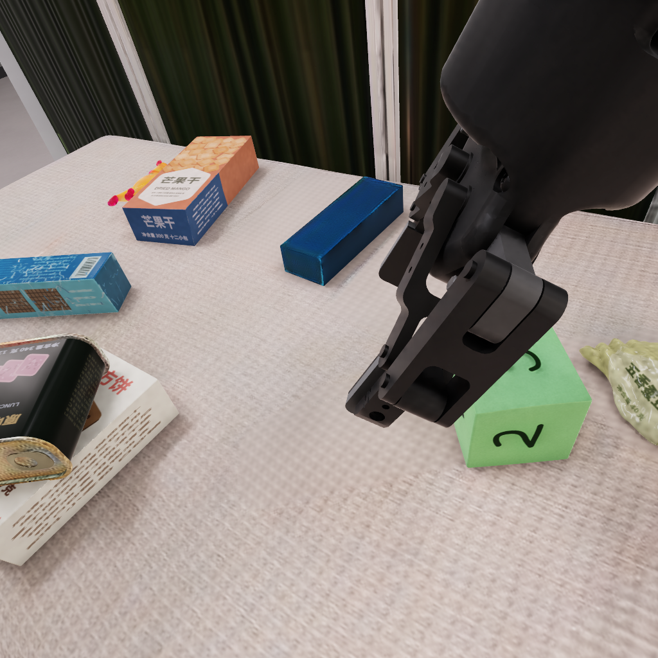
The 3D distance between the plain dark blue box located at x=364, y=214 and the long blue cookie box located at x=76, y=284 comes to 0.310 metres.
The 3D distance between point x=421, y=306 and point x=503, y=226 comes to 0.037 metres.
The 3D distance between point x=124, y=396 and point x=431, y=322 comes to 0.289 metres.
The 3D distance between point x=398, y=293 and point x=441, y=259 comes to 0.019 metres.
